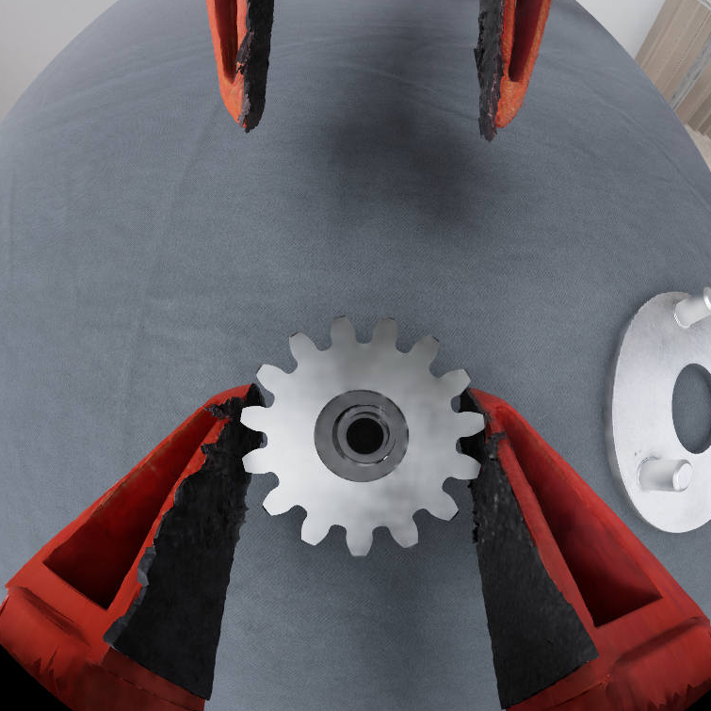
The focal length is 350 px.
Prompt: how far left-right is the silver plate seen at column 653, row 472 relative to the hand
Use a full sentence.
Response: With respect to the gripper tips, the lateral displacement of the silver plate seen at column 653, row 472 is 125 millimeters to the right.

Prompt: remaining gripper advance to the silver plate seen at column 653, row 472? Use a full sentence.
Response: To be level with the silver plate seen at column 653, row 472, the gripper must still advance 16 millimeters.

